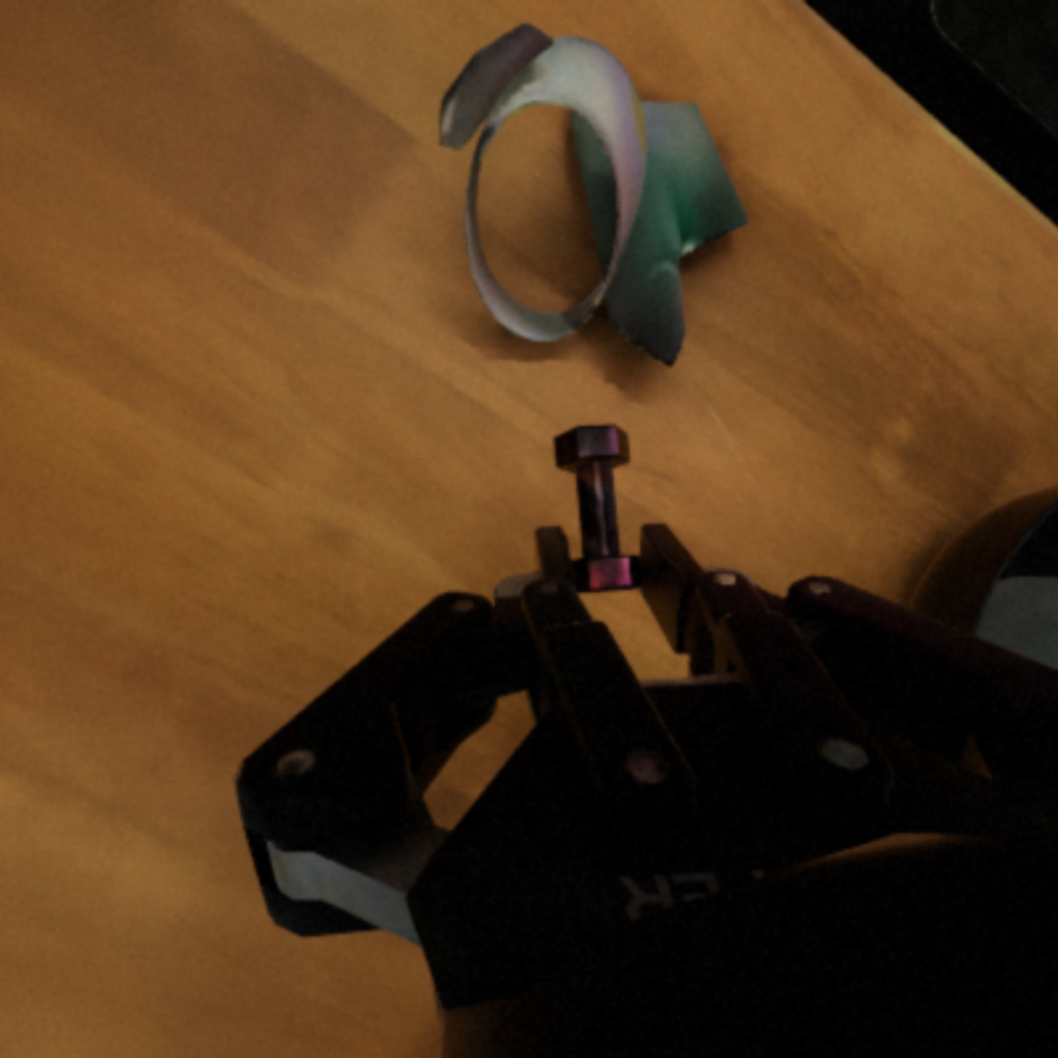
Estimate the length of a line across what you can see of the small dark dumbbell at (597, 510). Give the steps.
Physical size ~ 4.7 cm
Edges: (589, 426), (605, 592)
Size in the image = sqrt((605 - 589)**2 + (592 - 426)**2) = 167 px
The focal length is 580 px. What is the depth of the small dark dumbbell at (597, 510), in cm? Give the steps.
Depth = focal length * physical size / size in the image = 580 * 4.7 / 167 = 16.3 cm
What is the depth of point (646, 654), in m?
0.272
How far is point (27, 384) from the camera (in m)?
0.222
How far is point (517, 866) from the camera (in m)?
0.067
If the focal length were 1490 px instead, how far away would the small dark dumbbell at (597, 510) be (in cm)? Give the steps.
Depth = focal length * physical size / size in the image = 1490 * 4.7 / 167 = 41.9 cm
